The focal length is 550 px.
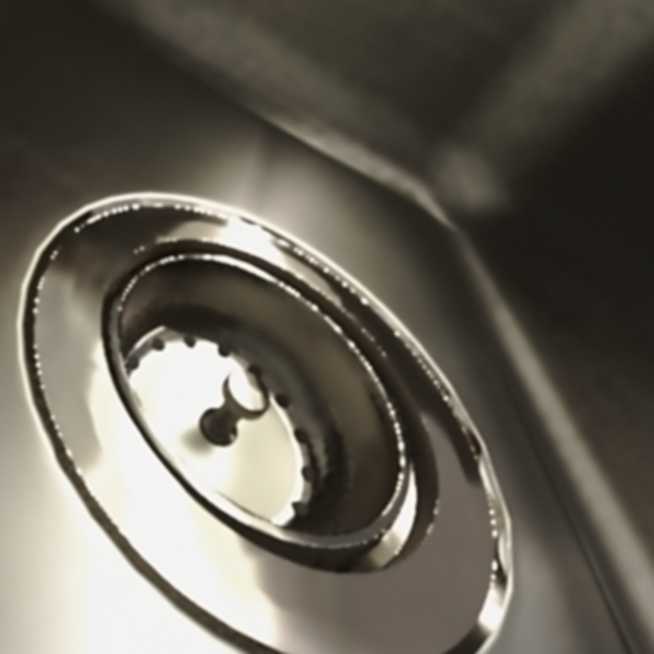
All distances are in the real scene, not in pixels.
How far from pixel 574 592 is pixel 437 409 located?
4.3 cm

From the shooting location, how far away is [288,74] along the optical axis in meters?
0.264

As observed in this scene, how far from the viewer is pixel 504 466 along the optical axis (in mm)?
159

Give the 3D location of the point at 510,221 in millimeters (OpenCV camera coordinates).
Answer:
(82, -56, 284)

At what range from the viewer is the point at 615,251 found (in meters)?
0.230

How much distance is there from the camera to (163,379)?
0.143m

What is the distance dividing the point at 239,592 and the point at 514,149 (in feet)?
0.855

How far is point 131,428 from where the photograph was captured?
0.094 meters

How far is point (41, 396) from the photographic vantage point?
84mm

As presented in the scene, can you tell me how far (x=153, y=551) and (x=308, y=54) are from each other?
25.0 centimetres

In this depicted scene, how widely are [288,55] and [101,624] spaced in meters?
0.260

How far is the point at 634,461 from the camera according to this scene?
18.0 centimetres

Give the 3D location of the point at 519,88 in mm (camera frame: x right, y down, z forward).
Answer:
(90, -122, 279)

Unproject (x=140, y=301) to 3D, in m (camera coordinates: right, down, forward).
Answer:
(-0.050, -0.008, 0.136)

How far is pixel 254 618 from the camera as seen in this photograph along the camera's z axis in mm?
88

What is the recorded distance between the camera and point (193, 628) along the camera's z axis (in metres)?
0.079

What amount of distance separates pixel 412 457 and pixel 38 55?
0.563ft
